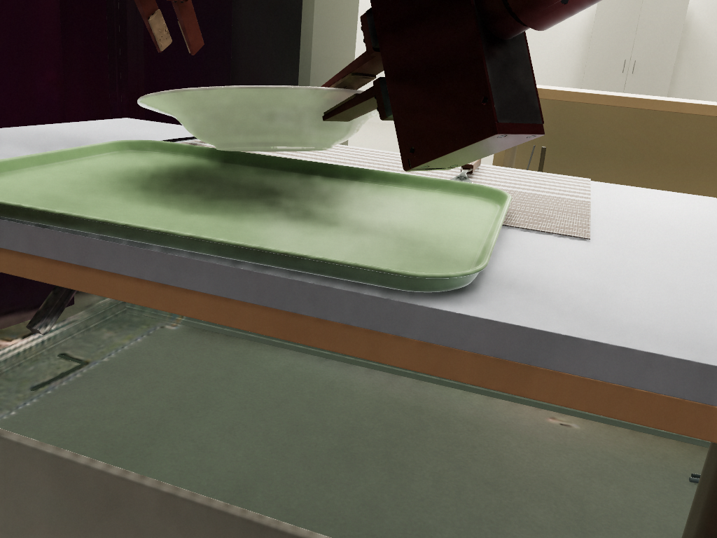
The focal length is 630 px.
Which is the more distant of point <415, 183> and the green tray at <89, 192>? Answer: Point <415, 183>.
Out of point <230, 225> and point <456, 52>, which is closer in? Answer: Point <456, 52>.
Depth-wise, the white deep plate at <304, 127> or point <502, 148>: which comes first? Answer: Point <502, 148>.
What's the camera depth reading for point <101, 154> in mm? Answer: About 583 mm.
Point <528, 171> vs point <141, 195>, which is nearer the lens? Answer: Point <141, 195>.
What's the straight distance from the green tray at <89, 192> over to the white deep plate at <304, 127> in mm? Answer: About 161 mm.
If you stretched a string from point <528, 171> straight to point <101, 154>, how long would it be in mm? Answer: About 467 mm.
